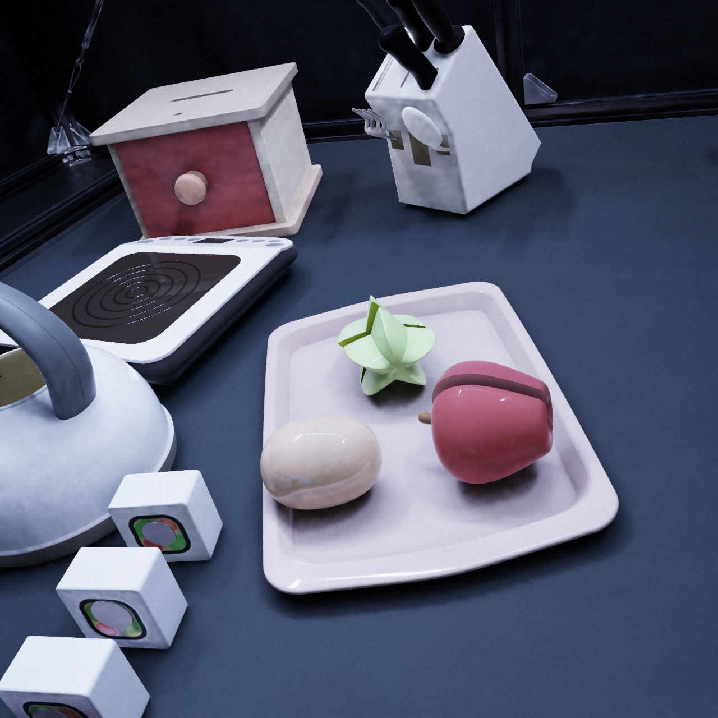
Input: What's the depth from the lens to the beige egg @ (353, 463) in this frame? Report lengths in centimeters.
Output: 30.9
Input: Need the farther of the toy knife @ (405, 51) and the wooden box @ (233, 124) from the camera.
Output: wooden box
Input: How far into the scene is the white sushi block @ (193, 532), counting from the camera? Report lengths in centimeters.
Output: 31.2
